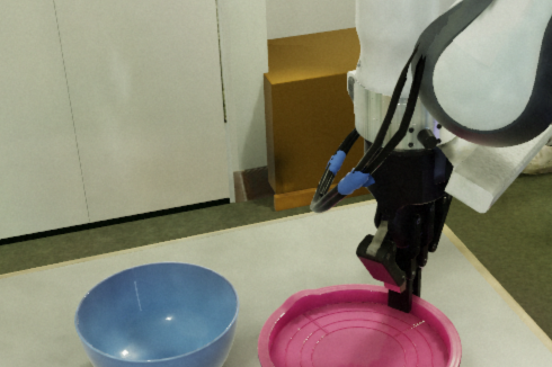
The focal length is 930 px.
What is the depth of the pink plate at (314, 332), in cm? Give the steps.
Real span ≈ 17.3 cm
Edge pixels: (258, 352), (461, 352)
Apparent span = 461 - 258 = 203 px
Depth = focal length × real span / apparent span = 930 × 17.3 / 203 = 79.3 cm
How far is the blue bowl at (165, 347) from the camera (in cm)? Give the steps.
Real span ≈ 14.7 cm
Edge pixels: (76, 329), (236, 329)
Apparent span = 236 - 76 = 160 px
Depth = focal length × real span / apparent span = 930 × 14.7 / 160 = 85.4 cm
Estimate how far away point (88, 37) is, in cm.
228.0
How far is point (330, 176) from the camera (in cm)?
83.9
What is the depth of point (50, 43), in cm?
225.9
